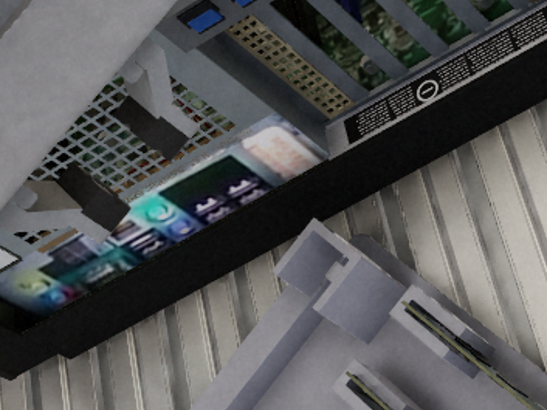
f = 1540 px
Input: Checking: how far is the spot at column 182, row 260 from my camera right now?
Options: 69 cm | 49 cm
Output: 69 cm
Input: How far from the spot at column 358, row 112 is the spot at column 50, row 362?
Options: 38 cm | 72 cm | 20 cm | 11 cm
Output: 20 cm
Input: Give me the range from the camera to the spot at column 358, row 112.
Options: 99 cm | 220 cm | 66 cm | 147 cm
Output: 66 cm
Input: Could you estimate how far the spot at column 151, row 220 is from the camera?
Options: 135 cm | 190 cm | 68 cm | 96 cm
Output: 68 cm
